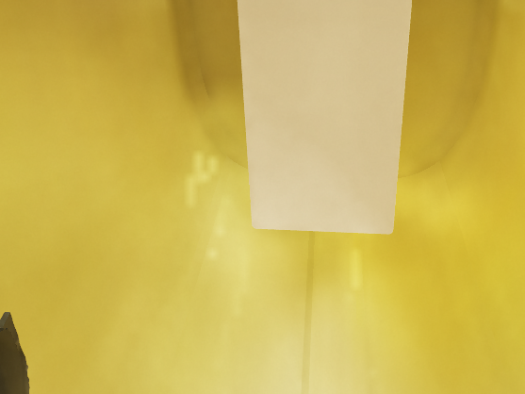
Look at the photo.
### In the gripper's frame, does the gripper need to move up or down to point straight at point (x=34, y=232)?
down

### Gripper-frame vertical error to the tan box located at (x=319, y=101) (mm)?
16 down

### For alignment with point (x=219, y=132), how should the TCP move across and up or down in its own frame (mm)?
67 left, 96 down

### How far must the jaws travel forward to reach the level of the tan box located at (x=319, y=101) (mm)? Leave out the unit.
148

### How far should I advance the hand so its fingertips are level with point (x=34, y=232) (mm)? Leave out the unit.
112

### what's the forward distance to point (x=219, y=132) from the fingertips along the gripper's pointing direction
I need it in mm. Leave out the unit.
310

